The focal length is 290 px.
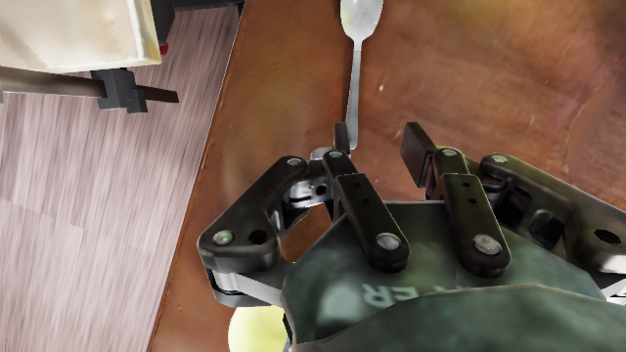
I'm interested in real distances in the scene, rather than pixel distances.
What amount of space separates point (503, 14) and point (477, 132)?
8.7 centimetres

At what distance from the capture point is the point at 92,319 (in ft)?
3.998

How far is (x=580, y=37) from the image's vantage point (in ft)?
0.699

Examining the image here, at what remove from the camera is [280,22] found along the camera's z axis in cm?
21.8

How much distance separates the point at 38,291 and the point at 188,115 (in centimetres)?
101.5

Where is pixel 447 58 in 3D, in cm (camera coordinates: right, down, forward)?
(10.4, -9.1, 22.0)

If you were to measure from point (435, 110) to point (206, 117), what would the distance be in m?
0.907

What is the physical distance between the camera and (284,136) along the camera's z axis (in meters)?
0.240

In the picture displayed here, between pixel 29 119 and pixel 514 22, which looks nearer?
pixel 514 22

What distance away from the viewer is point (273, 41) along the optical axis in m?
0.221

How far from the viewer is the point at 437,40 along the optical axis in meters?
0.217

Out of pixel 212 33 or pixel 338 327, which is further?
pixel 212 33

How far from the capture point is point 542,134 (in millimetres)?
232

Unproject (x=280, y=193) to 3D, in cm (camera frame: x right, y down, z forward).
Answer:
(-1.2, 0.6, 10.6)

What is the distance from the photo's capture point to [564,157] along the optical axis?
23.6 centimetres

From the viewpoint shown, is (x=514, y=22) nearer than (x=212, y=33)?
Yes

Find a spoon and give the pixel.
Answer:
(368, 17)

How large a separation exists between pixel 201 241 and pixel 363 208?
1.95 inches
